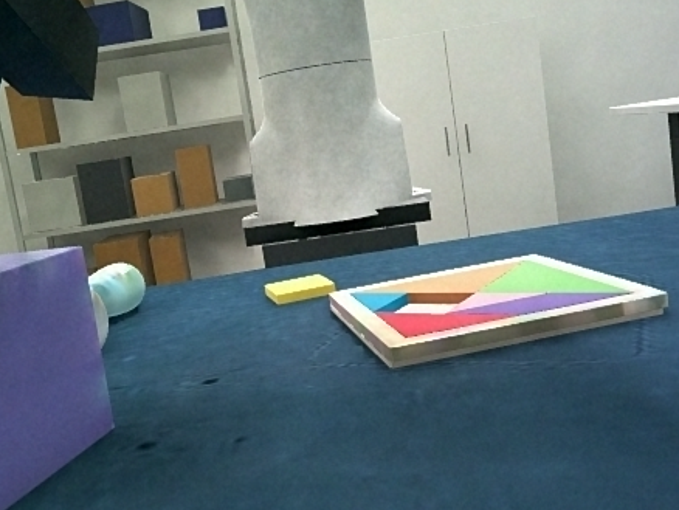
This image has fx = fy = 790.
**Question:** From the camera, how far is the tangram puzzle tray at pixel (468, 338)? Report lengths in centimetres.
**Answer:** 31.5 cm.

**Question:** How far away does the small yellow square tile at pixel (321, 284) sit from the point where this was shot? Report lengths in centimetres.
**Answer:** 46.2 cm.

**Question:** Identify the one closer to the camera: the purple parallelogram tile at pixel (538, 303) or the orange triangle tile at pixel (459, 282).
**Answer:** The purple parallelogram tile.

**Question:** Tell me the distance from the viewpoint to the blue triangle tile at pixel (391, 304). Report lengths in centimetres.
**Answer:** 38.4 cm.

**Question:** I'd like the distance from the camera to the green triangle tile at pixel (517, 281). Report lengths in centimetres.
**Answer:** 38.9 cm.

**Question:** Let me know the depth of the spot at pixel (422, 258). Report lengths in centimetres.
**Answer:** 53.2 cm.

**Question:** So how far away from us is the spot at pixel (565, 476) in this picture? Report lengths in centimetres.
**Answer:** 20.7 cm.

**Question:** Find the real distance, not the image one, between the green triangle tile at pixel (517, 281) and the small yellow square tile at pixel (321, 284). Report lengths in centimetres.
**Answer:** 12.1 cm.

